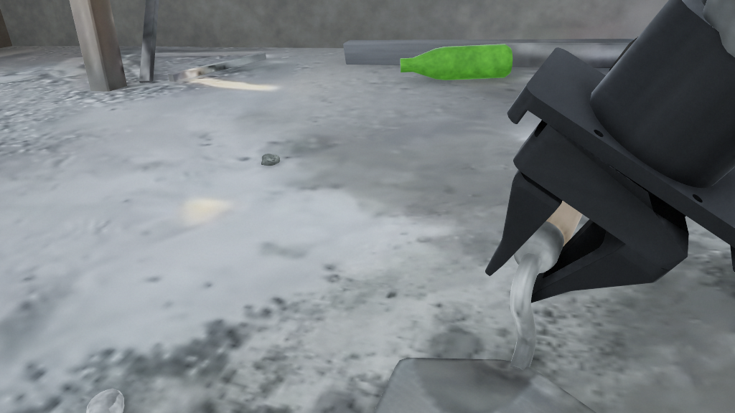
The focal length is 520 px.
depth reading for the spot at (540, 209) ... 21 centimeters
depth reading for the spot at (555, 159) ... 19 centimeters
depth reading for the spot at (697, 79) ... 17 centimeters
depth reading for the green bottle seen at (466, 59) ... 102 centimeters
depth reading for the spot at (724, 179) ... 20 centimeters
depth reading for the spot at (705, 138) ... 17 centimeters
